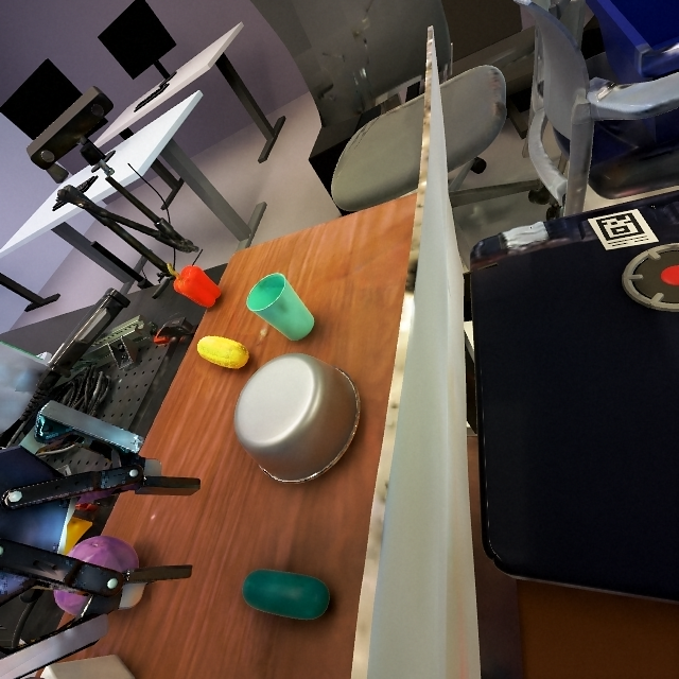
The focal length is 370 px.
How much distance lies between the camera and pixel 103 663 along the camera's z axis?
0.297 m

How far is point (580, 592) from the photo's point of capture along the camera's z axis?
12.17 inches

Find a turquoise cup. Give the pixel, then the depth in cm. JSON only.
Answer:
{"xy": [291, 313], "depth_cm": 39.2}

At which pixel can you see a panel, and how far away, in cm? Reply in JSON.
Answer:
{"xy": [441, 641], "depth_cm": 19.1}

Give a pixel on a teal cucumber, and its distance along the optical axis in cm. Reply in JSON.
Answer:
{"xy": [272, 598], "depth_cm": 25.6}

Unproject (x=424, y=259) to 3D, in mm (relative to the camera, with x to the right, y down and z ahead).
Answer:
(42, -39, 184)

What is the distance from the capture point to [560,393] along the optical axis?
0.354 metres

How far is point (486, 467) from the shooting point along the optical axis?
34.9 cm

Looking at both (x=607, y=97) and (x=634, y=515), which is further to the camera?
(x=607, y=97)

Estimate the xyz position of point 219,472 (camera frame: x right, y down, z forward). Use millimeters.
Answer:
(-120, 133, 374)

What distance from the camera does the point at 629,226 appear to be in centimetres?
41.3

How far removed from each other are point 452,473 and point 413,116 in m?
1.145

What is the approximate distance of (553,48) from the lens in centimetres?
59.5

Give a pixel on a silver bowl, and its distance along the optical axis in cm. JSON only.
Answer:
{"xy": [316, 410], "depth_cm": 29.8}

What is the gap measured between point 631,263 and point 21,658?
53.8cm

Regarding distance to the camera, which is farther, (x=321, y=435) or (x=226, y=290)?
(x=226, y=290)

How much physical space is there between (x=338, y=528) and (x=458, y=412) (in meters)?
0.153

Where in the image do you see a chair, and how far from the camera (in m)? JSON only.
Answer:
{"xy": [604, 107], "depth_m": 0.544}

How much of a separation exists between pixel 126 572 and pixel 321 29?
140.7 centimetres

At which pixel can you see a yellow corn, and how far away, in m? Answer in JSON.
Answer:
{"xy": [232, 357], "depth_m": 0.424}

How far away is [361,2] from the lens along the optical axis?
41.64 inches

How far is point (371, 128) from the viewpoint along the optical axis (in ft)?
4.036
